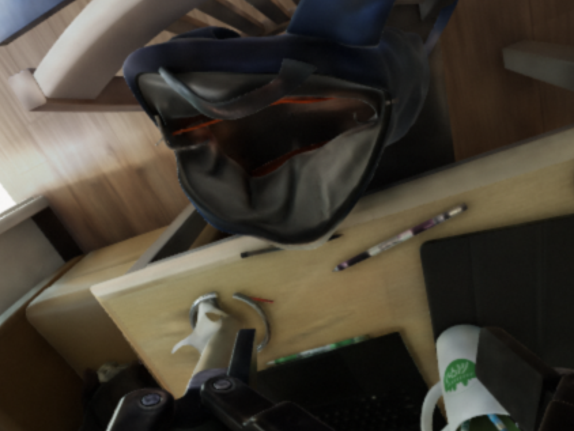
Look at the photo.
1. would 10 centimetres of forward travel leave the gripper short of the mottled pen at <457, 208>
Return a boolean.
True
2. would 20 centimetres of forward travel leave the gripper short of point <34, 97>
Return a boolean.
True
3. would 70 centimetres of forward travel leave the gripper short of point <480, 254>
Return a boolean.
False
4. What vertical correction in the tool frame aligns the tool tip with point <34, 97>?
Up 13.1 centimetres
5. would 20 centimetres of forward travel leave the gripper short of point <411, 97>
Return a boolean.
True
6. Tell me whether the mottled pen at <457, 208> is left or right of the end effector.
right
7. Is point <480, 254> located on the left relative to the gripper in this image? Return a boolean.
False
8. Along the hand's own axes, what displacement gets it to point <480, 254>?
Right 21.1 centimetres, then down 4.3 centimetres, then forward 32.1 centimetres
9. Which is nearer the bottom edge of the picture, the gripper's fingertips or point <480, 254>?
The gripper's fingertips
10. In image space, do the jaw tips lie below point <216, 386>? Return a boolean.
False
